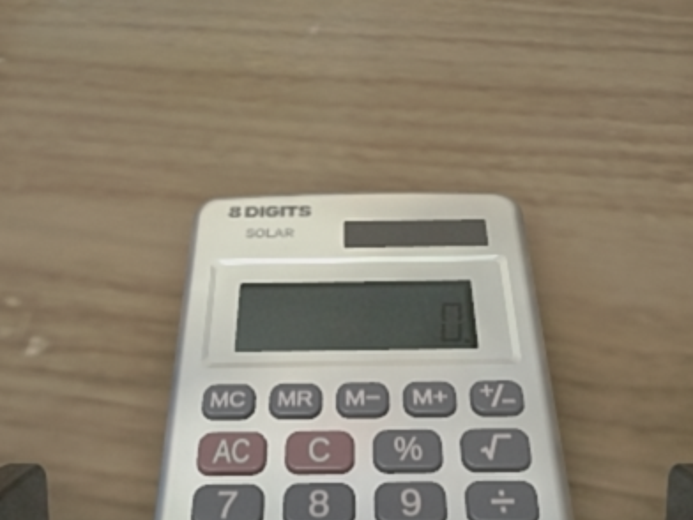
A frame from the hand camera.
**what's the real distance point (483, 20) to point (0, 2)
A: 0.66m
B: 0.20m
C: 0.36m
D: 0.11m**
D: 0.11m

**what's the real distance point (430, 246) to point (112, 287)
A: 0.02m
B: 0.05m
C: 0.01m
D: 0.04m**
B: 0.05m

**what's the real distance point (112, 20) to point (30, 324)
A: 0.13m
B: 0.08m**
B: 0.08m

